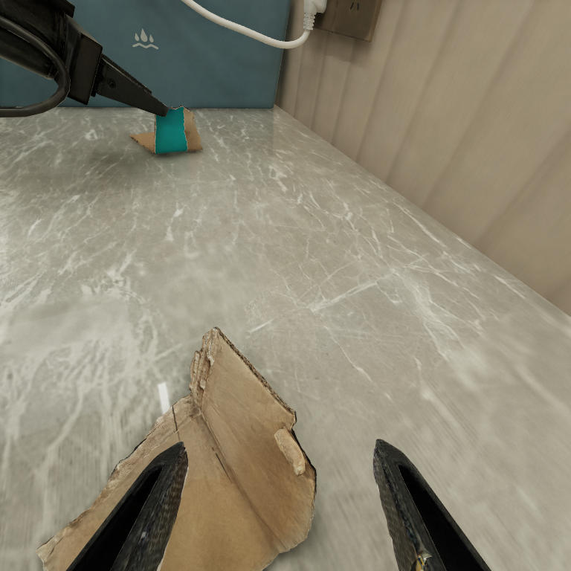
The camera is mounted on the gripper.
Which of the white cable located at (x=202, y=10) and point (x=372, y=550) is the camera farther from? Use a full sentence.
Given the white cable located at (x=202, y=10) and point (x=372, y=550), the farther one from the lens is the white cable located at (x=202, y=10).
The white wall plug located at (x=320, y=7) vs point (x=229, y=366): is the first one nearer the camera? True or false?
false
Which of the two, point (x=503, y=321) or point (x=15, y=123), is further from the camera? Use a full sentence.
Of point (x=503, y=321) and point (x=15, y=123), the more distant from the viewpoint is point (x=15, y=123).
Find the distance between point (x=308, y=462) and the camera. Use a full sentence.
Point (x=308, y=462) is at a depth of 9.3 centimetres.
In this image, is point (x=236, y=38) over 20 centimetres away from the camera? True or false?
true
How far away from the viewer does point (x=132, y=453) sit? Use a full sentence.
Along the camera's viewing axis, point (x=132, y=453) is 13.0 centimetres out.
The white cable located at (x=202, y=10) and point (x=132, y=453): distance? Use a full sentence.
The straight-line distance between the white cable located at (x=202, y=10) and point (x=132, y=453) is 54.1 centimetres.
